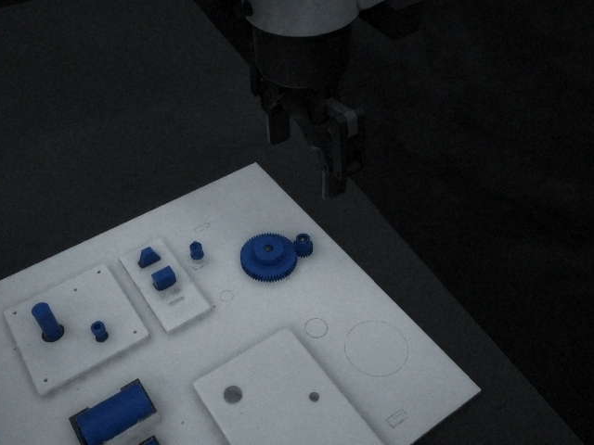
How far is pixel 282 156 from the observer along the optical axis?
0.777 m

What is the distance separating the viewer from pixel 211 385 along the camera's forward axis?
21.11 inches

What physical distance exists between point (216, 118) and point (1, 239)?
0.321 m

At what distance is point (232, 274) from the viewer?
2.093ft

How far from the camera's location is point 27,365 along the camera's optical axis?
554mm

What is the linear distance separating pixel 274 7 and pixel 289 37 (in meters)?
0.026

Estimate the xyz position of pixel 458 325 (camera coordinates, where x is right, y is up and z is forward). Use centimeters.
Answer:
(16.4, -10.5, 60.3)

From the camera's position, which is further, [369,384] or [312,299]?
[312,299]

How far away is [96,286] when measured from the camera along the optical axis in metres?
0.616

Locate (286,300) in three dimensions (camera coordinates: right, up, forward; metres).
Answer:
(-0.011, -0.081, 0.615)

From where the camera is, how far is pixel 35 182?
743 millimetres

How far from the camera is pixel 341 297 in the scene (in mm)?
619

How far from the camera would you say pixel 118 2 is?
3.466 feet

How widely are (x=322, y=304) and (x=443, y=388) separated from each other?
0.143 m

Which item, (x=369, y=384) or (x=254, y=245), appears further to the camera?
(x=254, y=245)

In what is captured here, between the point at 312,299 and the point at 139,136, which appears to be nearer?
the point at 312,299

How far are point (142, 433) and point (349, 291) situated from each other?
0.805ft
